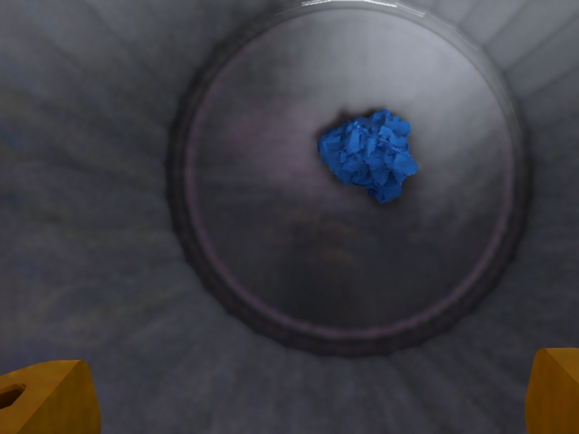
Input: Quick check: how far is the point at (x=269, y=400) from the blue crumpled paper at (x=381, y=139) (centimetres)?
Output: Close to 14 centimetres.
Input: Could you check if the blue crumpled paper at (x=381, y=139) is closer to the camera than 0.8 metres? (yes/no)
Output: yes
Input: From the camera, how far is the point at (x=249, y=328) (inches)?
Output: Around 14 inches.
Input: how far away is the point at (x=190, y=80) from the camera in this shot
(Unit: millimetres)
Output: About 374 millimetres from the camera.
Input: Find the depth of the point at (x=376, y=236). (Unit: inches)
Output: The depth is 15 inches.
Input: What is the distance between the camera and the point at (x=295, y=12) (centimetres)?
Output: About 38 centimetres.
